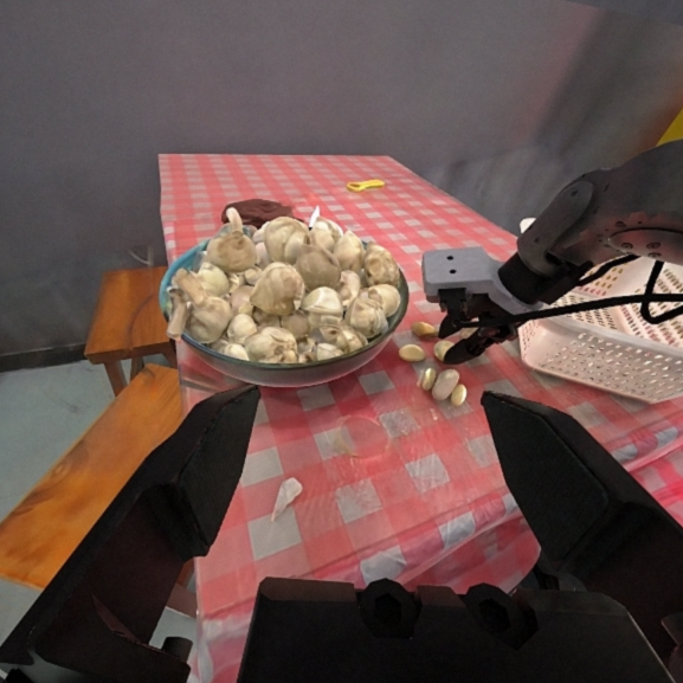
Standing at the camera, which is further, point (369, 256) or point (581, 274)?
point (369, 256)

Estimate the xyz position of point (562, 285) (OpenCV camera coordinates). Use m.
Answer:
(0.175, -0.039, 0.246)

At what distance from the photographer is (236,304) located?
315 mm

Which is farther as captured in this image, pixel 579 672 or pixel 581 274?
pixel 581 274

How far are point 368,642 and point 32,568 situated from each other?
0.682 metres

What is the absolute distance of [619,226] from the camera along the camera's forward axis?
19.4cm

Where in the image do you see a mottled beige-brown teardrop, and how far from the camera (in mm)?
(386, 268), 328 mm

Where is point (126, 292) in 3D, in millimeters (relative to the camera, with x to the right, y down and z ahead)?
(-682, -133, 913)

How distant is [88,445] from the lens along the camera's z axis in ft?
1.748

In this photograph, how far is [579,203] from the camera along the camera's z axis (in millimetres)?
224

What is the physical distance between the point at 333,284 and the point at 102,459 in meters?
0.578

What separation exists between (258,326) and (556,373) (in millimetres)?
368

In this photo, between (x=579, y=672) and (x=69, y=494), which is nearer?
(x=579, y=672)

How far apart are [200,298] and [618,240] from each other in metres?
0.305

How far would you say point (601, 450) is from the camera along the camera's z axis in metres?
0.063

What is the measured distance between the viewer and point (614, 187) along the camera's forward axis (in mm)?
204

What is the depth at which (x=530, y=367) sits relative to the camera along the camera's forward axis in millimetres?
380

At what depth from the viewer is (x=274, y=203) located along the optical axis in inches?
27.35
